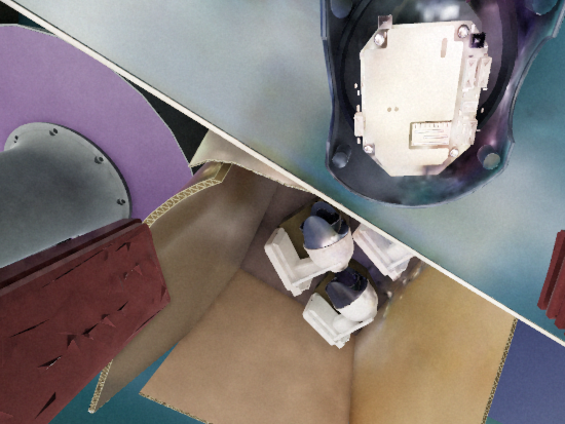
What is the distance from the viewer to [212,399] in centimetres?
62.3

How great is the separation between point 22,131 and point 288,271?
0.58m

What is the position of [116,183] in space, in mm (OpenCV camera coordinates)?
(-322, -38, 801)

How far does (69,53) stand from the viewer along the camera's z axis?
74.8cm

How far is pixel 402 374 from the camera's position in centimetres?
59.6

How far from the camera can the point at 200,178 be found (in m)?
0.34

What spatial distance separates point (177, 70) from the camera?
0.25 metres

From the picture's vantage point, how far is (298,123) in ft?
0.77

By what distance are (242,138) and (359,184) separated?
0.11 m

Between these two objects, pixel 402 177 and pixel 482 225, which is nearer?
pixel 402 177

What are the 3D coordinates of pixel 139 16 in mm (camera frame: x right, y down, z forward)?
(-75, -107, 243)

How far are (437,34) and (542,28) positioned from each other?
4.0 centimetres

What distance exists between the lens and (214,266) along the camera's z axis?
643 mm

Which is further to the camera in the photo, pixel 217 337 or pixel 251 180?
pixel 217 337

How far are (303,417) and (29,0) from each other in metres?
0.74

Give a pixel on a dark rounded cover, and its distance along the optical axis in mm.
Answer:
(423, 15), 152 mm

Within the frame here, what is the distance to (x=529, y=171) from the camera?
19.6 centimetres

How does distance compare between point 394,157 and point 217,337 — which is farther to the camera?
point 217,337
